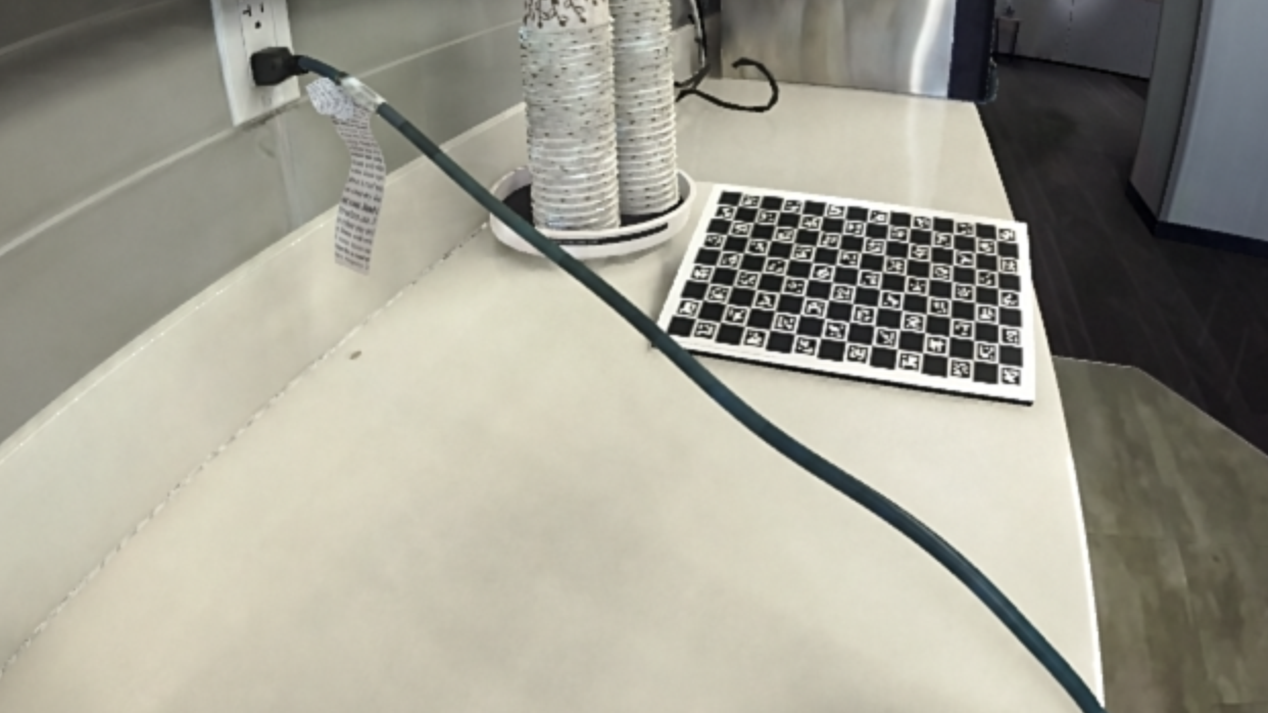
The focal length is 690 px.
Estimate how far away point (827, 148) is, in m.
0.979
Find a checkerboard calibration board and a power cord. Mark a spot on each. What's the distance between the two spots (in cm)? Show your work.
Checkerboard calibration board: at (758, 309), depth ≈ 54.9 cm
Power cord: at (346, 109), depth ≈ 40.9 cm
Difference in the image plane ≈ 31.4 cm
Depth difference = 54.9 − 40.9 = 14.0 cm
Straight-line distance = √(difference in the image plane² + depth difference²) = √(31.4² + 14.0²) = 34.4 cm
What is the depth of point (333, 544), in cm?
35.4
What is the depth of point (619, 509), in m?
0.393
